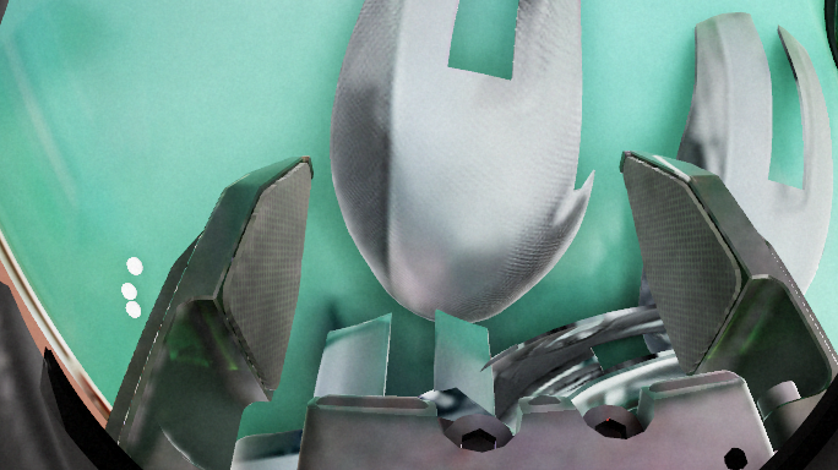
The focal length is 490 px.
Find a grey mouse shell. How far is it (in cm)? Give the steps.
Position in the image: (431, 134)
Endpoints: (330, 125), (581, 105)
Span in pixels = √((581 - 330)² + (125 - 105)²) = 252 px
Real span ≈ 5.8 cm
Distance = focal length × real span / span in pixels = 490 × 5.8 / 252 = 11.3 cm
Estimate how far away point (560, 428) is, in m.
0.030
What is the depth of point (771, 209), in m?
0.107
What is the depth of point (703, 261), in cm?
7.1
